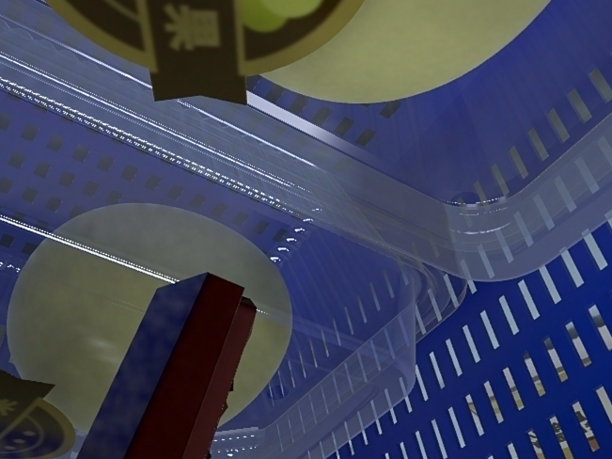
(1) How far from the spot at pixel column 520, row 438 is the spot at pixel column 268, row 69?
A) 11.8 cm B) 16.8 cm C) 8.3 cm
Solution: A
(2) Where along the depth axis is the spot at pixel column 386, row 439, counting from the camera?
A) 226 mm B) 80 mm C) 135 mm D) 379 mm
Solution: A
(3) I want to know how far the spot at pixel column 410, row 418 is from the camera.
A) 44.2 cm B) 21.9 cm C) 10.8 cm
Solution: B
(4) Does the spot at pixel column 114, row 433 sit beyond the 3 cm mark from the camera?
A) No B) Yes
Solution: B
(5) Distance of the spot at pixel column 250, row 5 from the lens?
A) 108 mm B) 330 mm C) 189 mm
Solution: A
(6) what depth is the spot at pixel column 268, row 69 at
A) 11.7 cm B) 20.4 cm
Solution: A
